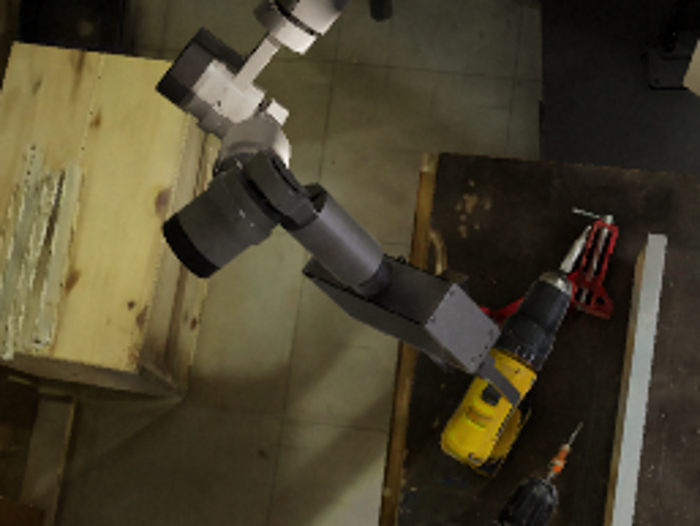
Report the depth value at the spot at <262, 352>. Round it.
Roughly 2.3 meters

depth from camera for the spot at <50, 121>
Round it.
Roughly 2.1 meters

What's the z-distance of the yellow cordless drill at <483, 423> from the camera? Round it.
Roughly 1.1 meters

